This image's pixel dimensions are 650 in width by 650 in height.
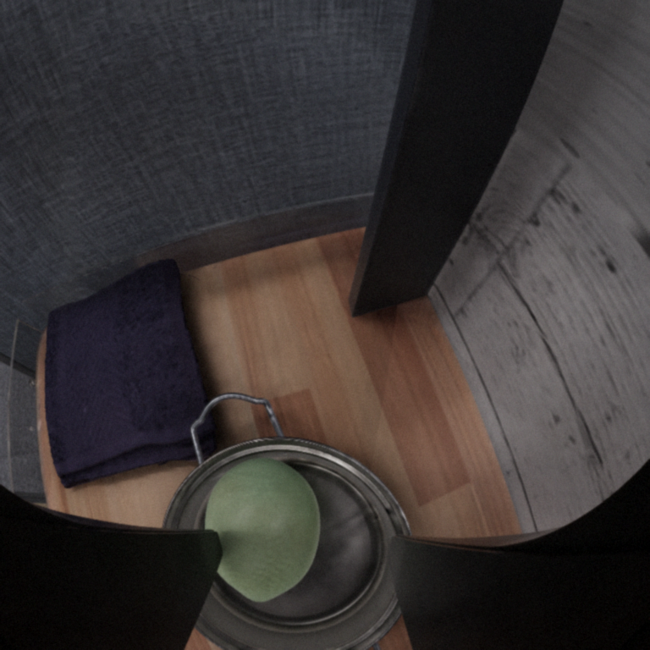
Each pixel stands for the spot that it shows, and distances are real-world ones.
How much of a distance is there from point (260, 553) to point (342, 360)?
10.1 cm

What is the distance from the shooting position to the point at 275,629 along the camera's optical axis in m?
0.10

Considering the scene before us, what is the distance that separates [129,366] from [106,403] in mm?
23

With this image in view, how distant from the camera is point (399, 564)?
70 millimetres

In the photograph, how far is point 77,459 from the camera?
0.12 m

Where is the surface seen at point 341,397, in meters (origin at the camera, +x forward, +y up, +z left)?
(0.153, -0.035, -0.008)

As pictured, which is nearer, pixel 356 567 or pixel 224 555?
pixel 224 555

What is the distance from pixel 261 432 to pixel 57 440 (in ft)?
0.37

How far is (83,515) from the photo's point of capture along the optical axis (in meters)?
0.12

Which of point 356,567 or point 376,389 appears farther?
point 376,389

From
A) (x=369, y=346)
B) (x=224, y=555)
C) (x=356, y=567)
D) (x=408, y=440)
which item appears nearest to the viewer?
(x=224, y=555)

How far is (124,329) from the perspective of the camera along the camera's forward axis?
0.15 m

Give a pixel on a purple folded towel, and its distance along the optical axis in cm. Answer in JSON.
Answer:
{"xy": [95, 377], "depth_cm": 13.5}

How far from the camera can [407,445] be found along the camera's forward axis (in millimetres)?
144

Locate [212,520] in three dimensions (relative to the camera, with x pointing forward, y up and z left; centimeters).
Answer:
(9.2, -6.7, 3.9)

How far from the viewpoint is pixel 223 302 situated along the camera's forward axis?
174 mm

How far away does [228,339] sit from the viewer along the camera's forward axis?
16.4cm

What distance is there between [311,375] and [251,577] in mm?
98
